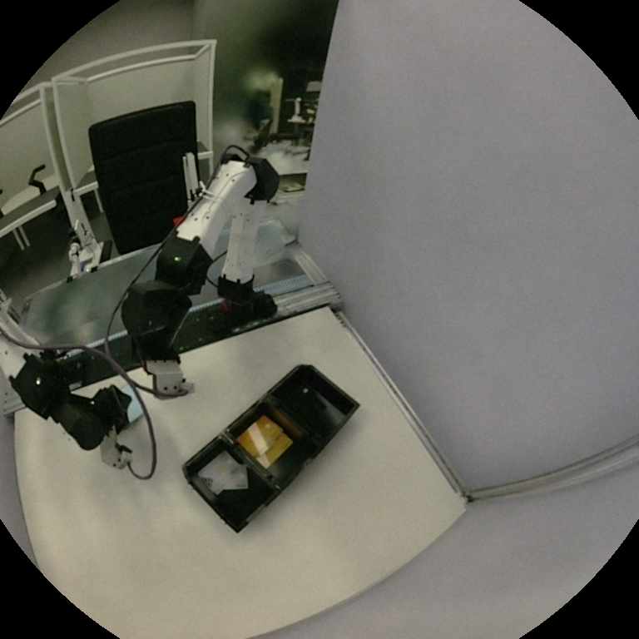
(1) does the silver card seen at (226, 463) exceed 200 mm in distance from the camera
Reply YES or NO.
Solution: YES
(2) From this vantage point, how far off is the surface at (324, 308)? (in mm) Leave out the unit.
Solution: 790
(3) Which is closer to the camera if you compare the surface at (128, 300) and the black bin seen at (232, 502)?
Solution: surface at (128, 300)
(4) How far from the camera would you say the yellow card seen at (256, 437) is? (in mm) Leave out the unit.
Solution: 516
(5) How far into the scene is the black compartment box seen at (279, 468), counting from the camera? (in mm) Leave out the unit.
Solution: 486
